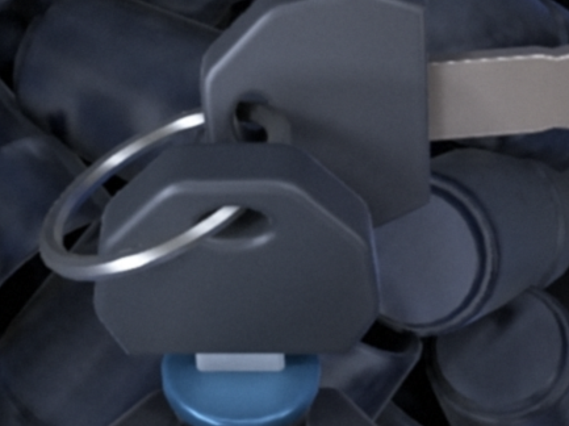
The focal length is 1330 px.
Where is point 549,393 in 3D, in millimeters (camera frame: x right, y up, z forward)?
(36, -24, 180)

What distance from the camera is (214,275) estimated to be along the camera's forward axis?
0.09m

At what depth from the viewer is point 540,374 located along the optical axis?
0.18 meters

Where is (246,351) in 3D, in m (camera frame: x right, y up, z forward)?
(-0.003, -0.010, 0.095)

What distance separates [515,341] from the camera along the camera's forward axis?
0.18 m

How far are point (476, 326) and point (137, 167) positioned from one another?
0.05m

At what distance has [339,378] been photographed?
0.16 m

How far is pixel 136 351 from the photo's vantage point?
95 mm

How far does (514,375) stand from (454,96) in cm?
9.1

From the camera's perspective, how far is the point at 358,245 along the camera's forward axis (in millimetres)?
87

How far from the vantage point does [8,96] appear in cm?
17.4

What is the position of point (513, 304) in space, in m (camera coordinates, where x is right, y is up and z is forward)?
(0.032, -0.013, 0.185)

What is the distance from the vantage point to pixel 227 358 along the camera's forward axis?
0.10 m

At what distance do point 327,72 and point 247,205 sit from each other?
1.5 cm

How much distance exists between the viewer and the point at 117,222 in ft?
0.29
